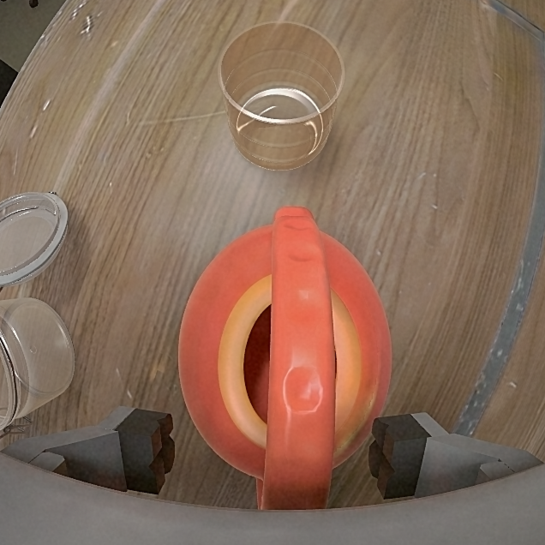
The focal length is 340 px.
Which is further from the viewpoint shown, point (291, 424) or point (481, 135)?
point (481, 135)

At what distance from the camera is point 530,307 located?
0.211m

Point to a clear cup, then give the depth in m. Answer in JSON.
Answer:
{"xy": [271, 115], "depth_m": 0.205}

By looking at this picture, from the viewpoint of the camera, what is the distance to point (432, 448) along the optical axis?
6.5 cm

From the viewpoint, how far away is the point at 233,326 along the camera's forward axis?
0.131 m

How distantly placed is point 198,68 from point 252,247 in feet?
0.490

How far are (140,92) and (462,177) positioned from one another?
241mm

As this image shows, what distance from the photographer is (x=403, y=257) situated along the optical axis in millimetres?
210

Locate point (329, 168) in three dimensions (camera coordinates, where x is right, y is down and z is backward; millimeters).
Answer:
(37, -67, -209)

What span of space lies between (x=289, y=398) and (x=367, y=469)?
200 millimetres

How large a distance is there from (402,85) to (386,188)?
0.083 meters

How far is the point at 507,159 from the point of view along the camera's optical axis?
0.208 meters

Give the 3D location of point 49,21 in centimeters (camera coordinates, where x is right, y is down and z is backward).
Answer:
(-108.6, -119.3, -105.5)

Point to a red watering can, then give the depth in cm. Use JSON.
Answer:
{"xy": [292, 339], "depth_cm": 7.3}

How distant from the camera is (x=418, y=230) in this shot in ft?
0.688

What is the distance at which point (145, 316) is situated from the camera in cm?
21.3

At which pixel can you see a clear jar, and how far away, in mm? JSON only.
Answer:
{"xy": [20, 355], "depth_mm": 154}

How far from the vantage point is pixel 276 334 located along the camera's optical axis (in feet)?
0.249

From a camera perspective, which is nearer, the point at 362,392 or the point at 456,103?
the point at 362,392
